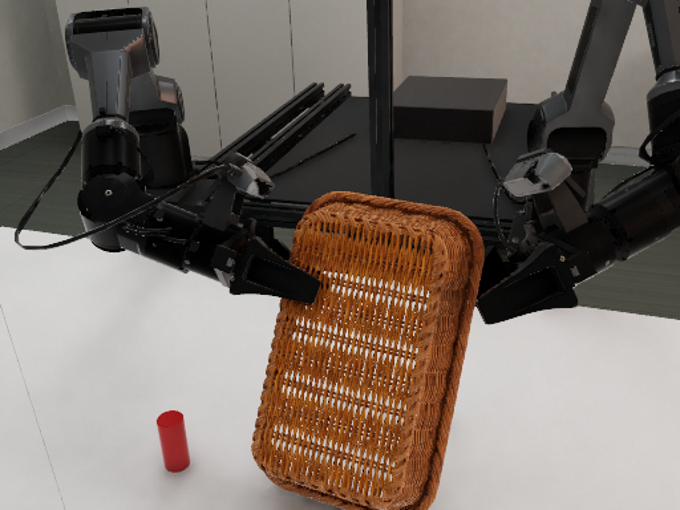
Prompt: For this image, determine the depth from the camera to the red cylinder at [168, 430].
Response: about 734 millimetres

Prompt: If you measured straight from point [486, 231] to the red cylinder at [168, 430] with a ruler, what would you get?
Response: about 609 millimetres

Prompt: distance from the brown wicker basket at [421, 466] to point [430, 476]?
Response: about 19 millimetres

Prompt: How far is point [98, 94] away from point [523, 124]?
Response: about 1053 millimetres

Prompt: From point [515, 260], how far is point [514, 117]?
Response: about 1010 millimetres

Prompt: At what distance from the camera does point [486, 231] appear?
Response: about 1146 millimetres

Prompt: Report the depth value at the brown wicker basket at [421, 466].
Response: about 658 millimetres

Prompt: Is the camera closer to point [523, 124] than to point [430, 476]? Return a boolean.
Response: false

